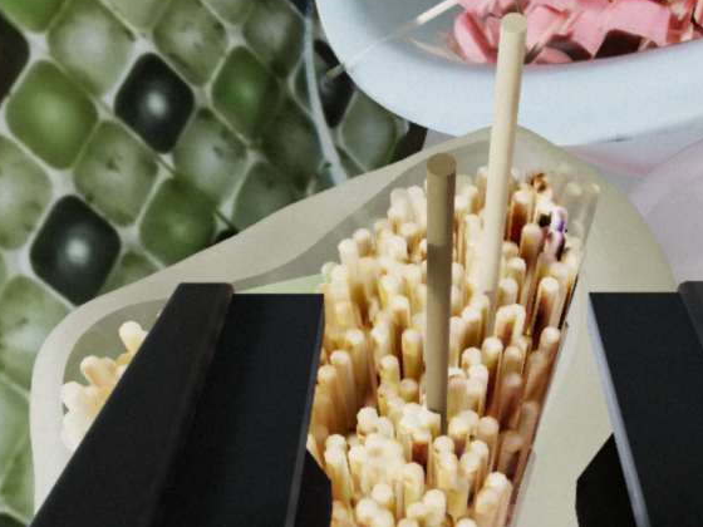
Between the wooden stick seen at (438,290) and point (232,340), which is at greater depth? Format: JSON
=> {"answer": "wooden stick seen at (438,290)"}
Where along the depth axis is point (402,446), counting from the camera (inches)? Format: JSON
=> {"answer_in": 5.6}
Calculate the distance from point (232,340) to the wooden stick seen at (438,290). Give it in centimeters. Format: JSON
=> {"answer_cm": 3.2}
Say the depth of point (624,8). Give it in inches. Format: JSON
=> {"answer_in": 11.1}
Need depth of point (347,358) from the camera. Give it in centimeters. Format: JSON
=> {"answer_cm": 15.1}
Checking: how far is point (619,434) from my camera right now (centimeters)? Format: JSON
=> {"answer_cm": 8.5}
